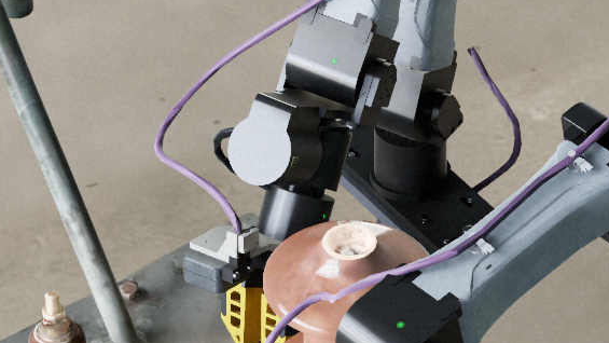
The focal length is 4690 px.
The long grey pipe near (x=12, y=4) and the surface at (x=207, y=77) sit about 0.6 ft from each other.
The z-distance from the camera to the long grey pipe near (x=12, y=4) is 12.7 ft.
The real-world distance between the surface at (x=418, y=31) and the surface at (x=374, y=263) is approximately 1.2 ft.
Measured point to point, the surface at (x=411, y=184) and the surface at (x=423, y=104) are 0.3 ft apart.
The surface at (x=374, y=263) lies at roughly 11.9 ft from the camera.
